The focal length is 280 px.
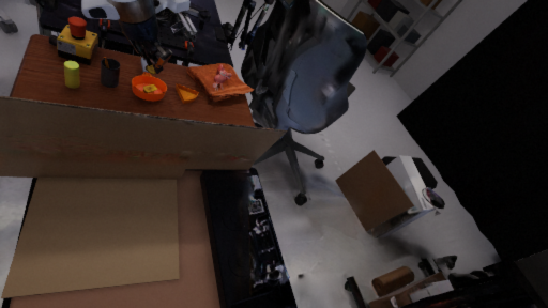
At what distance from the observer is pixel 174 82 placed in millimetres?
870

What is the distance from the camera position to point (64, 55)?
28.73 inches

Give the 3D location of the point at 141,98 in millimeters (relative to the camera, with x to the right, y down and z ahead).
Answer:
(-363, -151, 771)

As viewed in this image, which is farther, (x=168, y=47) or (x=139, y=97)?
(x=168, y=47)

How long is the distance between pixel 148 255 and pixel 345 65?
96.8 centimetres

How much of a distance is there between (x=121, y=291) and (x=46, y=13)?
82.9 cm

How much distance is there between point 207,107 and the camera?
868mm

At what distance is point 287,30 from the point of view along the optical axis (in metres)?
1.176

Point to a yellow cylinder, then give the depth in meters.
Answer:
[69,72], 0.657 meters

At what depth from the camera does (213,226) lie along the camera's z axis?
0.721 metres

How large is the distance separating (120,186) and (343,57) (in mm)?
909

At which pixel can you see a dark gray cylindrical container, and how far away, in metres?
[110,74], 0.714 metres

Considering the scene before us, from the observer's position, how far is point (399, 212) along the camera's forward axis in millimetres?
1735

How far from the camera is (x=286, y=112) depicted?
4.585 ft

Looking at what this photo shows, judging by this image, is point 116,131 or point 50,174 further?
point 50,174

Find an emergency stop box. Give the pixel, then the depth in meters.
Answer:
[85, 51], 0.728 meters

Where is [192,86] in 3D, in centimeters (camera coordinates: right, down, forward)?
(-26.1, -21.7, 89.7)

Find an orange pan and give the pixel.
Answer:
[139,82]

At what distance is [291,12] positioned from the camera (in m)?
1.120

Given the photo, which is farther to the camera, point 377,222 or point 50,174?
point 377,222

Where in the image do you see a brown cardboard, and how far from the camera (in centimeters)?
(128,160), 68.7 centimeters

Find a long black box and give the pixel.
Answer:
(237,243)

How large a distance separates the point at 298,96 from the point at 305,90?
5.3 centimetres
